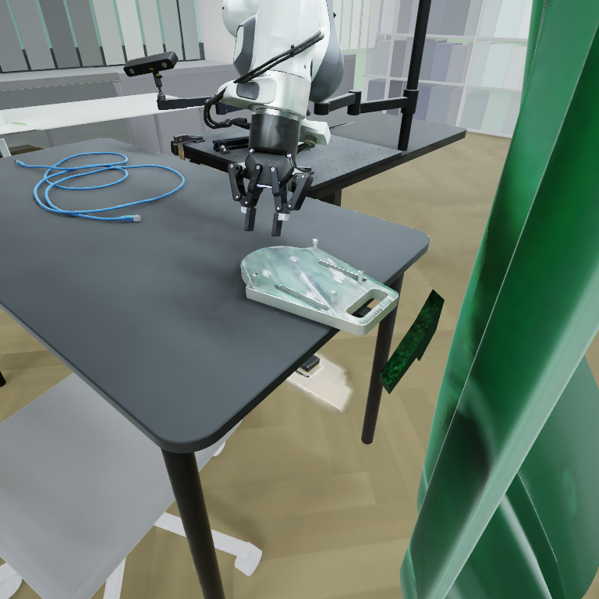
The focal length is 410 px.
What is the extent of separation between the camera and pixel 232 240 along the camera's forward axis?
84.7 cm

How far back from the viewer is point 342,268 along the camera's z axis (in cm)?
72.0

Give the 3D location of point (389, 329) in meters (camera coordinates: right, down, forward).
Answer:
(0.227, 0.076, 1.023)

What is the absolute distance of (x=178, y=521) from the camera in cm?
96.9

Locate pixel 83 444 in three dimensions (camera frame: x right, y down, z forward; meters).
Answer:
(-0.420, 0.284, 0.792)

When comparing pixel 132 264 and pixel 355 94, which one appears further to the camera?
pixel 355 94

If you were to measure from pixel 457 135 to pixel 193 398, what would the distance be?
1.553 metres

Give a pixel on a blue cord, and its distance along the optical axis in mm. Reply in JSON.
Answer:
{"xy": [125, 219], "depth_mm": 908}

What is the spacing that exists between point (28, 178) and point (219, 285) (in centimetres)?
82.2

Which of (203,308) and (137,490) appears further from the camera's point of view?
(137,490)

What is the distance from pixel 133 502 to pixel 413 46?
1.382 metres

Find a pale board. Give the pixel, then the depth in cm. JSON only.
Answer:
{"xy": [309, 296], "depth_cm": 64.7}

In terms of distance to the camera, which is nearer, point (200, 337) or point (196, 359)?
point (196, 359)

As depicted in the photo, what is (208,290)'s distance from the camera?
69.4 cm

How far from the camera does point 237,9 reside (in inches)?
41.70

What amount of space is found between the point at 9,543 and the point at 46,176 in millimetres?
922

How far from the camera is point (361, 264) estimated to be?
0.773 metres

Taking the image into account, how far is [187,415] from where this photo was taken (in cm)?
47.9

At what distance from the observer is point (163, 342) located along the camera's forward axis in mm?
585
